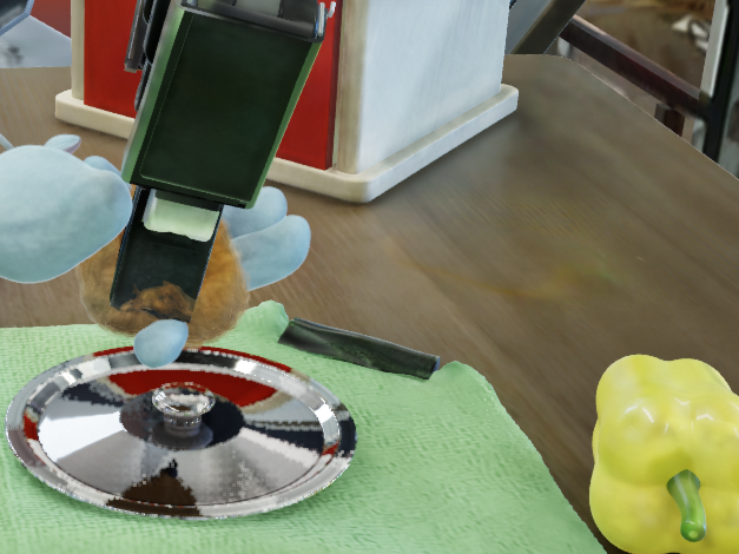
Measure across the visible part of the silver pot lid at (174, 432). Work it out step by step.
Real span ≈ 9.7 cm
Opposite edges: (5, 432), (356, 432)
Span in pixels = 356 - 5 = 351 px
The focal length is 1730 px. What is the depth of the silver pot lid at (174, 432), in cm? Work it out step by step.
Distance from the camera = focal length × real span / span in pixels = 1730 × 9.7 / 351 = 47.8 cm
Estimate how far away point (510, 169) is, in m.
0.703
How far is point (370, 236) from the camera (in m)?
0.630
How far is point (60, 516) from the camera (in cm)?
43.8
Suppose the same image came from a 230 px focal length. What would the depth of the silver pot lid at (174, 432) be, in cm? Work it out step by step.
Distance from the camera = focal length × real span / span in pixels = 230 × 9.7 / 351 = 6.4 cm
